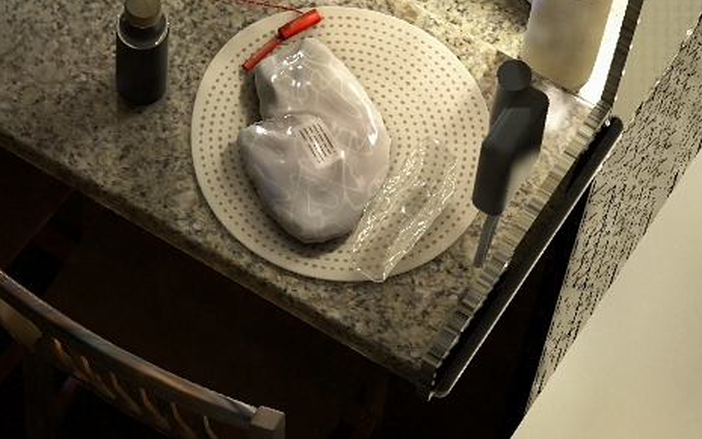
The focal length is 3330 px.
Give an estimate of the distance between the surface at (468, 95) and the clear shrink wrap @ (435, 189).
0.25 m
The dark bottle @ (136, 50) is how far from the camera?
4.44 m
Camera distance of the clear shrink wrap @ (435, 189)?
4.42 m
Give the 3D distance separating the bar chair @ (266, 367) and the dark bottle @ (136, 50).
0.59 m
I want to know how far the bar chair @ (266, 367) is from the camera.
4.80 m
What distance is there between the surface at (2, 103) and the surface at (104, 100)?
0.14 m
